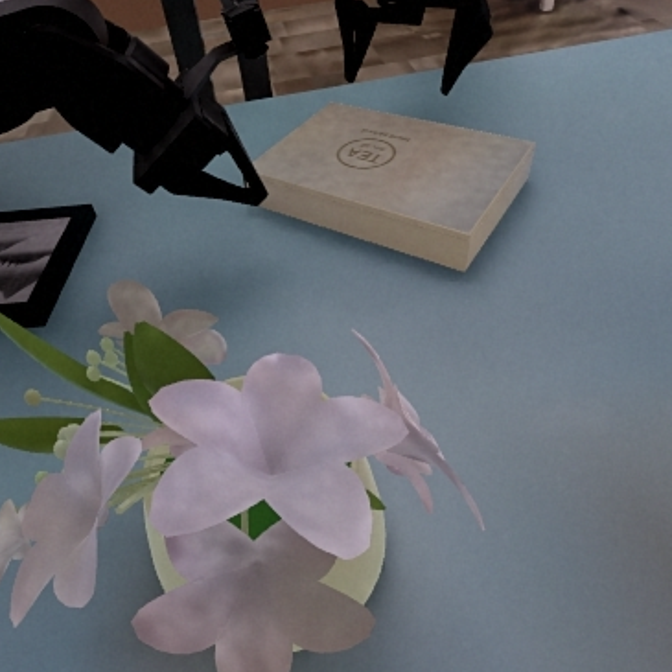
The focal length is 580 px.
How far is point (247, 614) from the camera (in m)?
0.178
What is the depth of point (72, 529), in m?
0.173
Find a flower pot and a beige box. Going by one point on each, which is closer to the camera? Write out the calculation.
Flower pot: pixel (291, 532), depth ≈ 16.5 cm
Beige box: pixel (461, 196), depth ≈ 46.8 cm
Compare the depths: 16.5 < 46.8
Answer: flower pot
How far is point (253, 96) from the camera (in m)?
0.945
